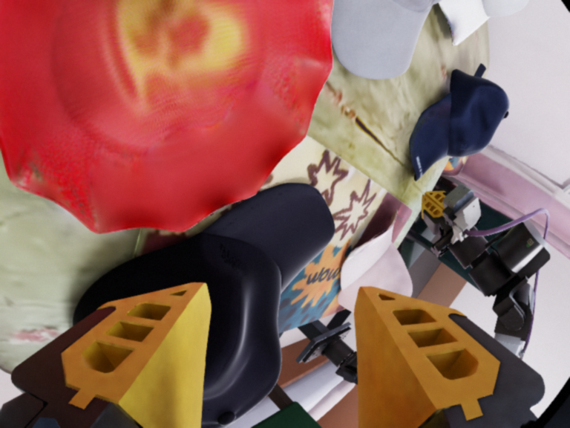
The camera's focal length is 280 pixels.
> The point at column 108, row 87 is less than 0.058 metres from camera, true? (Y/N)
N.
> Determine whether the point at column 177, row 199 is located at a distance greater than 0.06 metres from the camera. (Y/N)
Y.
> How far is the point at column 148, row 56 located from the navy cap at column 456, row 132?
About 0.454 metres.
